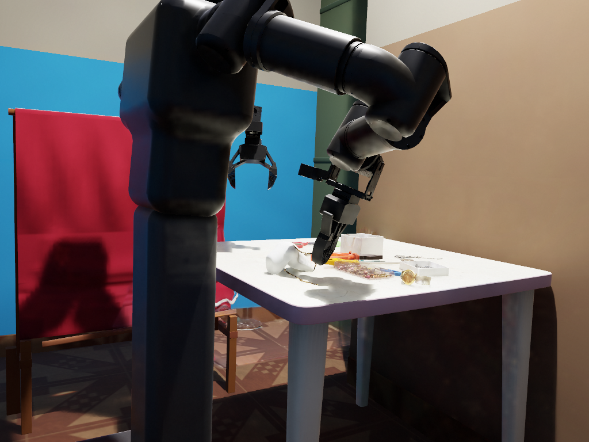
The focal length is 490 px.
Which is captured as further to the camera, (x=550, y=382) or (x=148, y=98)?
(x=550, y=382)

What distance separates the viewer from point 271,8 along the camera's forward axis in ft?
2.48

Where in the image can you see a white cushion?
(286, 254)

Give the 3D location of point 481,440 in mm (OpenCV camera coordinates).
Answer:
(579, 681, 1522)

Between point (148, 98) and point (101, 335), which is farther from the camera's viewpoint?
point (101, 335)

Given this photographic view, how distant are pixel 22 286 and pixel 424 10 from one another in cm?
167.8

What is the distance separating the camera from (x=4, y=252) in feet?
7.43

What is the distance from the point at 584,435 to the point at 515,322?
318 millimetres

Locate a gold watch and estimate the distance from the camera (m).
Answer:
(425, 280), 1.064 m

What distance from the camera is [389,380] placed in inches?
75.61

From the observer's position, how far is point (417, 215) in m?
1.77

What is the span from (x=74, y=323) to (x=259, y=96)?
5.451ft

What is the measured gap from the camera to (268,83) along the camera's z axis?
2.87m

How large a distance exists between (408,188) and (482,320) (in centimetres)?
54.3

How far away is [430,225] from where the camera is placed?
1719mm

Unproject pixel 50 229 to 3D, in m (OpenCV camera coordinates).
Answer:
(-0.831, 0.028, 1.674)

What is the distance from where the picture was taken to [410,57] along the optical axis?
0.70m

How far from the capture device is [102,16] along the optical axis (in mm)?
2370

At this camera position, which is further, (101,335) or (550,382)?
(101,335)

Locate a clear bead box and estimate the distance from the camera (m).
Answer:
(356, 265), 1.211 m
